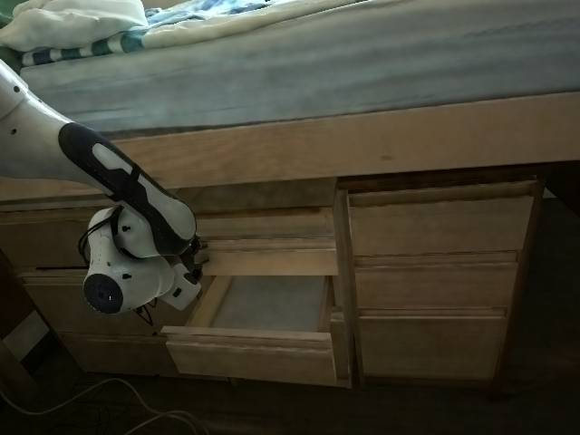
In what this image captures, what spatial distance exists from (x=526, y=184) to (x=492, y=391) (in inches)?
27.91

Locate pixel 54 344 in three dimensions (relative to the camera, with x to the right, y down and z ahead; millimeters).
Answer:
(-1013, 549, 1489)

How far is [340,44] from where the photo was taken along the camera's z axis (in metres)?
0.53

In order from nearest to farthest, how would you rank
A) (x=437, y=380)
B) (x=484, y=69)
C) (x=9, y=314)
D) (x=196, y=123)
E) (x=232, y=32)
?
1. (x=484, y=69)
2. (x=232, y=32)
3. (x=196, y=123)
4. (x=437, y=380)
5. (x=9, y=314)

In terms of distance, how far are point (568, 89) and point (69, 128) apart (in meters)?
0.69

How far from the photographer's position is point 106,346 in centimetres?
121.6

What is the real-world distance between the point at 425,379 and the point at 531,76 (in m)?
0.93

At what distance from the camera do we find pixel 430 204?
2.457 ft

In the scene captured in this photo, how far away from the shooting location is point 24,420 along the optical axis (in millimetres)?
1207

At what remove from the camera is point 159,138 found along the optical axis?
640 mm

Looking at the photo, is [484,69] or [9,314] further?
[9,314]

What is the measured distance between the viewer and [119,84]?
60.2 cm

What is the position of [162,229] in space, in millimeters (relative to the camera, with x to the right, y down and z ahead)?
(-197, 19, 535)

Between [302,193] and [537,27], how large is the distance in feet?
1.73

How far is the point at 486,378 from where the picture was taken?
101.1cm

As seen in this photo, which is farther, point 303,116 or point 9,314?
point 9,314

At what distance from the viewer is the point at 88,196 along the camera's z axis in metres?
0.91
